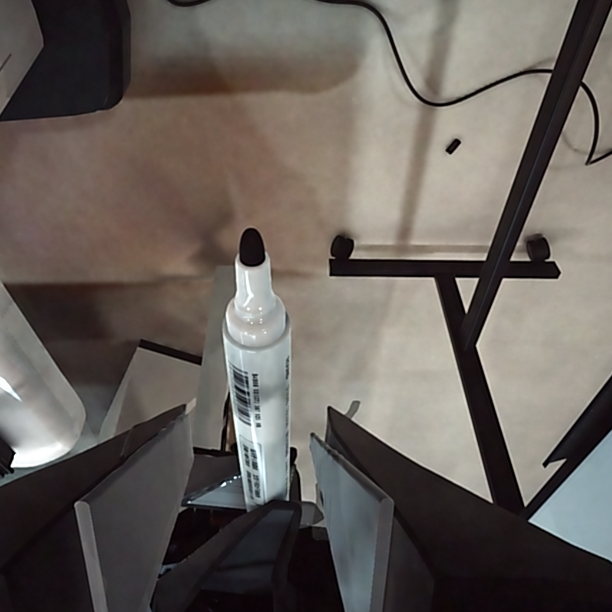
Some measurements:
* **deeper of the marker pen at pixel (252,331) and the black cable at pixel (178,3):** the black cable
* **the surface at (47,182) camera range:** 107.0 cm
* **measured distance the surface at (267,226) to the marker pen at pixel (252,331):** 109.5 cm
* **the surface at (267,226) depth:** 117.7 cm
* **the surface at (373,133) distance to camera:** 101.7 cm
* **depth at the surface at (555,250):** 125.9 cm
